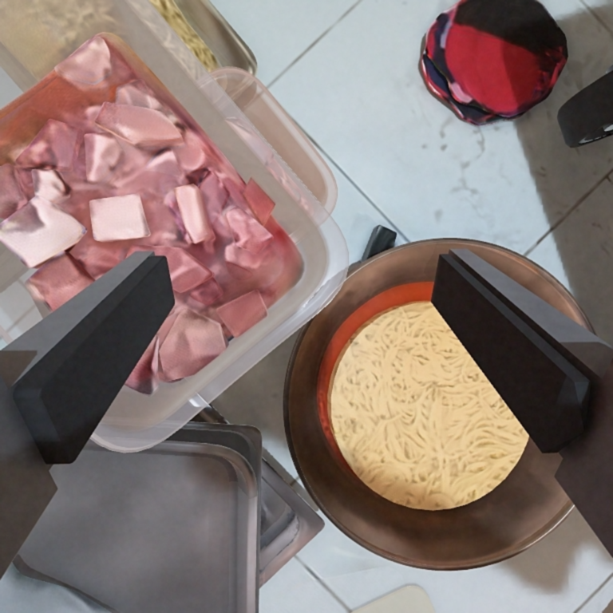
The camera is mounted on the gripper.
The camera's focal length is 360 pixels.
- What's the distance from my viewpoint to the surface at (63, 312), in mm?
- 55 millimetres
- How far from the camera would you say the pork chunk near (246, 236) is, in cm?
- 34.1 centimetres
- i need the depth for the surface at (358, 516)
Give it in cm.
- 41.1 centimetres
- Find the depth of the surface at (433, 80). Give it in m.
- 0.473 metres
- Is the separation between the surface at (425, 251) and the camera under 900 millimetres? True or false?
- true
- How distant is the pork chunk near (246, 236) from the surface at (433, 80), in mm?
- 350 millimetres
